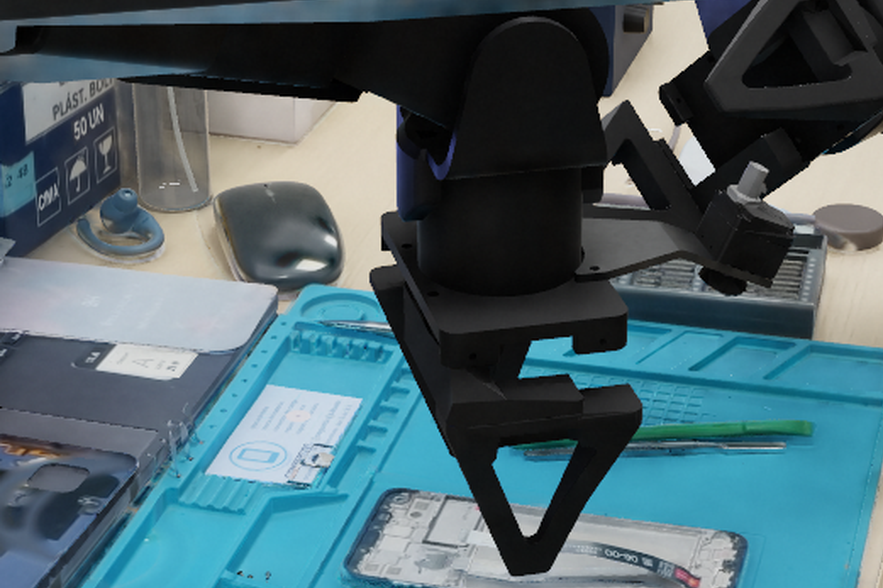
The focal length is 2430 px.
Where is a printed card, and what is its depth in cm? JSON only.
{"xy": [255, 444], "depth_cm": 109.9}
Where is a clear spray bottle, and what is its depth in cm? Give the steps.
Location: (160, 170)
Opposite edges: (137, 147), (208, 144)
Apparent size = √((208 - 137)² + (147 - 144)²) = 71 px
Real size ≈ 3.8 cm
Distance from the camera = focal length · real size / apparent size = 2430 · 3.8 / 71 = 130.1 cm
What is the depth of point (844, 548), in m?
1.035
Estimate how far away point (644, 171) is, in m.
1.052
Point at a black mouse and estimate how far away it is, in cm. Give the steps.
Location: (295, 217)
Opposite edges: (223, 250), (337, 223)
Apparent size = √((337 - 223)² + (250 - 223)²) = 117 px
Real size ≈ 6.0 cm
Distance from the camera = focal length · real size / apparent size = 2430 · 6.0 / 117 = 124.6 cm
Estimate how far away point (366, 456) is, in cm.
109.5
